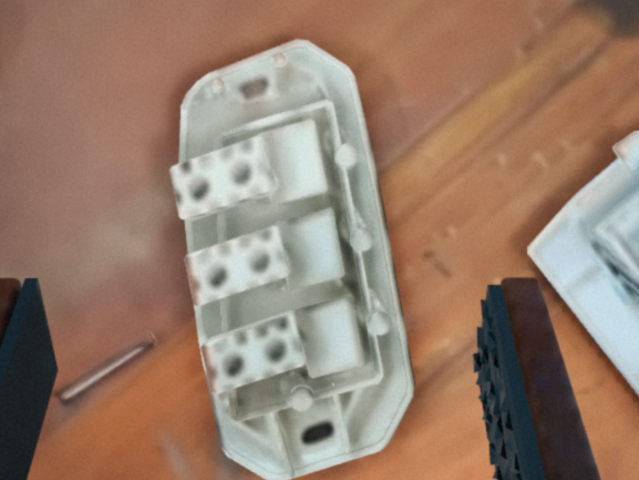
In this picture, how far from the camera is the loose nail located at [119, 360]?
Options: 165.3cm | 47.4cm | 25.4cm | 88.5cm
25.4cm
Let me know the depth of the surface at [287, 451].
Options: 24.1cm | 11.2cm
24.1cm
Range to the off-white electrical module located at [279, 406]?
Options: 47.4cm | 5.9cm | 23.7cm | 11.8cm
23.7cm
